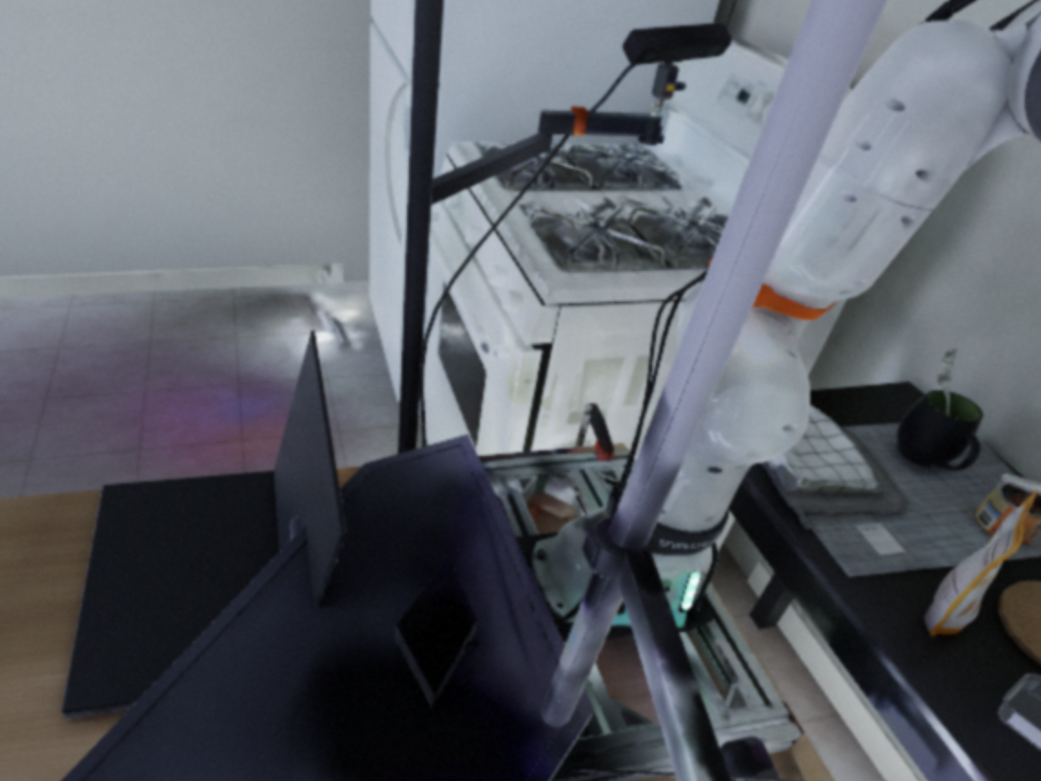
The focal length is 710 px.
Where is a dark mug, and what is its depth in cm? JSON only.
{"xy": [914, 438], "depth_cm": 118.4}
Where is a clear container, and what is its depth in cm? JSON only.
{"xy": [1034, 705], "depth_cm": 88.1}
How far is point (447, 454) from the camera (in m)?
0.944
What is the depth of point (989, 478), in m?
1.207
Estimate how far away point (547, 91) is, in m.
1.766
